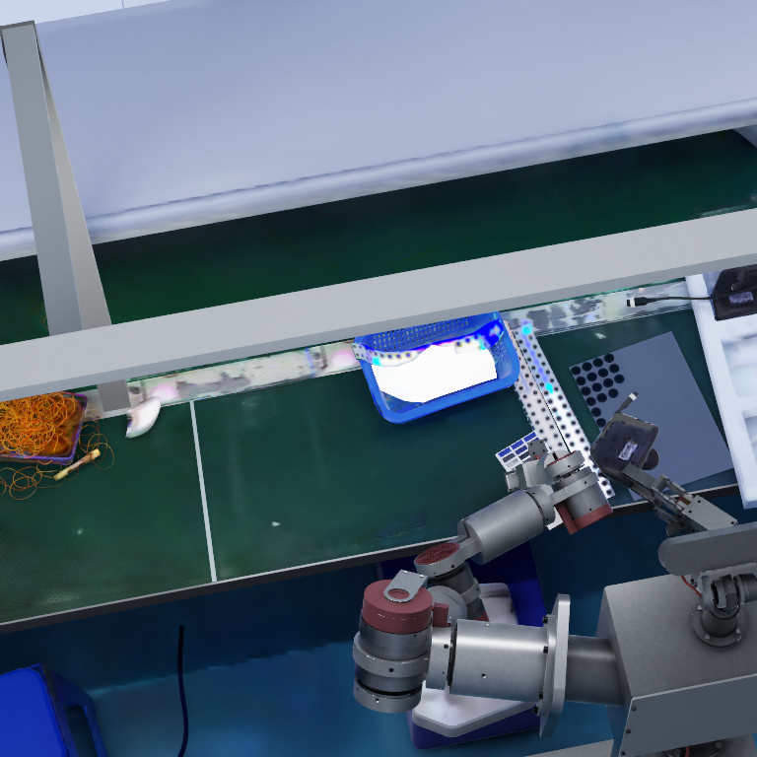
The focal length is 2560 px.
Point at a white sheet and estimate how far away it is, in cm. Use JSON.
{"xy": [458, 373], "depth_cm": 430.2}
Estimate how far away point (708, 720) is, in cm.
350.3
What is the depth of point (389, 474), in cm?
424.2
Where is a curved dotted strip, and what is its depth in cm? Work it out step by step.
Location: (489, 334)
Opposite edges: (355, 357), (502, 333)
Span in the image = √((502 − 355)² + (357 − 333)²) = 149 px
Physical span ≈ 24.8 cm
Depth = focal length × physical span ÷ span in the image = 2560 × 24.8 ÷ 149 = 426.1 cm
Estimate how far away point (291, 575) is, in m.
4.196
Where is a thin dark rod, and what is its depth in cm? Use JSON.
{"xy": [178, 669], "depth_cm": 467.3}
